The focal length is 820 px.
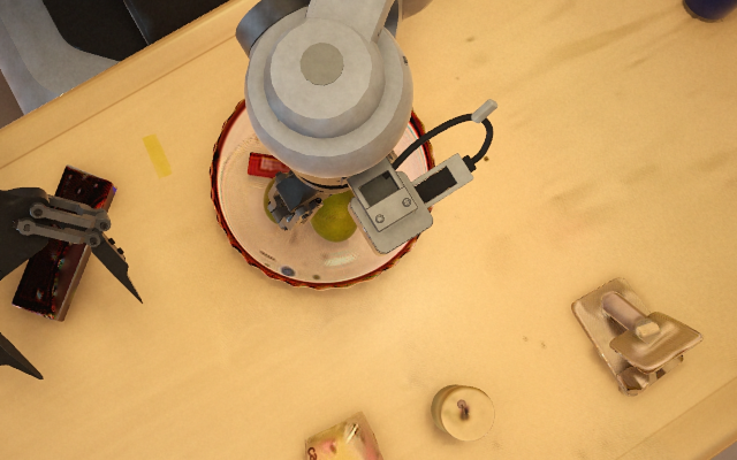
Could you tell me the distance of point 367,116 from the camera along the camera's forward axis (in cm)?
42.6

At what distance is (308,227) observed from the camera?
843 millimetres

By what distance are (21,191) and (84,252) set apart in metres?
0.278

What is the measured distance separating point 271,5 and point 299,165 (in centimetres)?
8.7

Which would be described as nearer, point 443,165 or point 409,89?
point 409,89

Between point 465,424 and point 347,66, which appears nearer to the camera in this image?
point 347,66

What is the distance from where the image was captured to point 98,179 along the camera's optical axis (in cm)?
83.8

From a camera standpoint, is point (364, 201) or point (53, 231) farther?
point (53, 231)

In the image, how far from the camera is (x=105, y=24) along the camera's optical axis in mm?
1048

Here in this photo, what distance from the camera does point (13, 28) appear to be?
41.46 inches

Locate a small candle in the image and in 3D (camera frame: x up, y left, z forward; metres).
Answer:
[462,416], at (-0.172, -0.086, 0.754)

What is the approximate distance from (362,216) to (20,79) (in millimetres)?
737

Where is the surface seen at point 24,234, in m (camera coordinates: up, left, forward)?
(-0.003, 0.230, 0.547)

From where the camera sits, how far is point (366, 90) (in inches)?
16.31

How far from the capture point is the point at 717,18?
35.69 inches

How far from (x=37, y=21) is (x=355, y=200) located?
722 mm

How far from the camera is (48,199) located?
576 millimetres

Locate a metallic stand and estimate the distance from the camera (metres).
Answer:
(629, 354), 0.771 metres

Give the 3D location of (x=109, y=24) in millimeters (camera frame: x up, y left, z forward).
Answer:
(263, 331, 1048)
